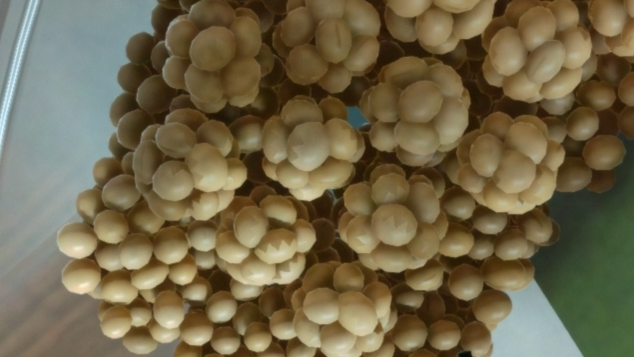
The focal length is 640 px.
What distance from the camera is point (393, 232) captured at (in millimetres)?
107

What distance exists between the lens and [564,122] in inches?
4.92

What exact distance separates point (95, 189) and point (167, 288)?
2.5 centimetres

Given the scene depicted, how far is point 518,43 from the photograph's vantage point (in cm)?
10.5

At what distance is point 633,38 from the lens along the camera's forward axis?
103 mm

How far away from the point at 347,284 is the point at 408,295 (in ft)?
0.067

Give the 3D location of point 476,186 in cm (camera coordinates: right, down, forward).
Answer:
(2.7, 0.1, 11.1)

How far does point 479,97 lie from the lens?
5.02 inches

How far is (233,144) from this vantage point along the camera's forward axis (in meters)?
0.114

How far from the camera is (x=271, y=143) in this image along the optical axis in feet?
0.359

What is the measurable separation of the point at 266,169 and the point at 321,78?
19 millimetres

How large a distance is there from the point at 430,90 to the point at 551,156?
0.077 feet

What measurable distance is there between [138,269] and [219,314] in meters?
0.019

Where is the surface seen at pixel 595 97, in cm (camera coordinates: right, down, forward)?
(5.0, -1.5, 11.8)

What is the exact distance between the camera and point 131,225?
4.82 inches

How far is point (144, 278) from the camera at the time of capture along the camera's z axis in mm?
123

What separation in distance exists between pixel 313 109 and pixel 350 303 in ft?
0.113

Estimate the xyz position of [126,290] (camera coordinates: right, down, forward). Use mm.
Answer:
(-37, 22, 124)
